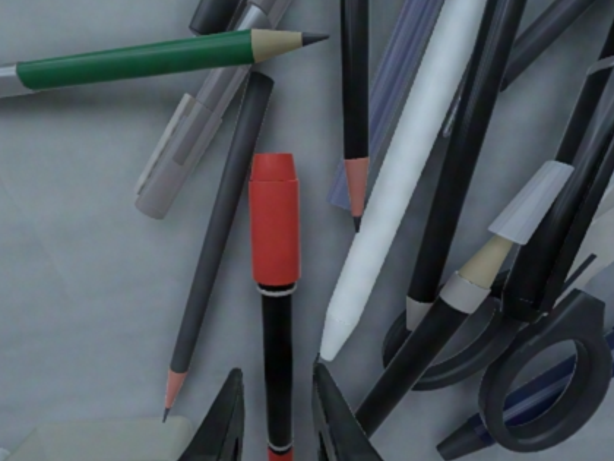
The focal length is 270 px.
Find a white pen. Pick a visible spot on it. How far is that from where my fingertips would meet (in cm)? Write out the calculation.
Where the fingertips would meet: pixel (277, 377), depth ~ 9.8 cm
White pen: pixel (341, 312), depth ~ 8.9 cm
Ahead = object depth - fingertip depth = 8.9 - 9.8 = -0.9 cm
Right of the fingertips ~ 2.1 cm
Down from the fingertips ~ -2.5 cm
Distance = sqrt(ahead**2 + right**2 + down**2) = sqrt((-0.9)**2 + 2.1**2 + (-2.5)**2) = 3.4 cm
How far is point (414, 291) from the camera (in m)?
0.085
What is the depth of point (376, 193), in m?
0.081
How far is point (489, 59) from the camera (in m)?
0.063
